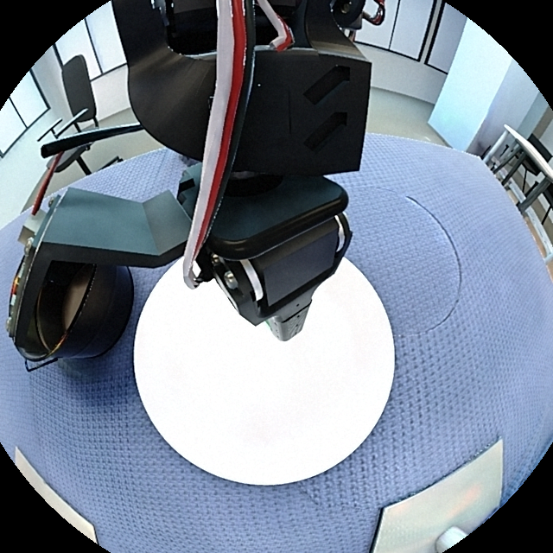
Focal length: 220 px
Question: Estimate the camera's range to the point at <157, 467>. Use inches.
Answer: 5.5 inches

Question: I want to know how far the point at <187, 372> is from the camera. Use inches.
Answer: 7.3 inches

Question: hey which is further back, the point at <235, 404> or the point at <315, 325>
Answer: The point at <315, 325>

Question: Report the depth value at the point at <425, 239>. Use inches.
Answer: 10.0 inches

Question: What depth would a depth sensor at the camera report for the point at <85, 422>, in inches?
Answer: 5.8 inches

